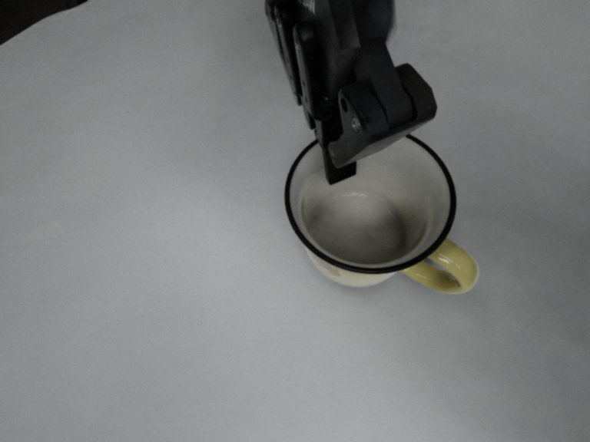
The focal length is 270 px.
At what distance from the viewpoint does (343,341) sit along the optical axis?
0.209 meters

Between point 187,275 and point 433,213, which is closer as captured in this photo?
point 433,213

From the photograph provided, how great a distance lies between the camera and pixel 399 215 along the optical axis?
0.223 metres

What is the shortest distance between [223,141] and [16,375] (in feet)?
0.914

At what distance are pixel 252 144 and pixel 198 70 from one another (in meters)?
0.145

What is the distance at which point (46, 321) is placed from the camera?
0.245m

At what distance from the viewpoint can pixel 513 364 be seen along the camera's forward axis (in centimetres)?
19.0

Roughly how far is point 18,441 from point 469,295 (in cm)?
37.0

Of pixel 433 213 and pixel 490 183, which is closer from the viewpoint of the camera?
pixel 433 213

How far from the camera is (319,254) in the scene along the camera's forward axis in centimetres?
14.4

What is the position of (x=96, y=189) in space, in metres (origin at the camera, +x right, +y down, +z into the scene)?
(-0.216, -0.035, 0.294)

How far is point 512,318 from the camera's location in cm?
20.1

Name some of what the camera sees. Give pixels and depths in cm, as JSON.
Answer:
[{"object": "yellow cup", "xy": [382, 242], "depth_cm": 22.0}]

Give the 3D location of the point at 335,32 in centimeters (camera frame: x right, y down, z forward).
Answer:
(1.3, -6.2, 8.9)

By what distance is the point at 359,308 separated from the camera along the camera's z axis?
0.217 m

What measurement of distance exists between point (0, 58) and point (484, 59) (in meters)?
0.665

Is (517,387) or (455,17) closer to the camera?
(517,387)

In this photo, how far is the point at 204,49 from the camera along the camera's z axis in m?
0.358
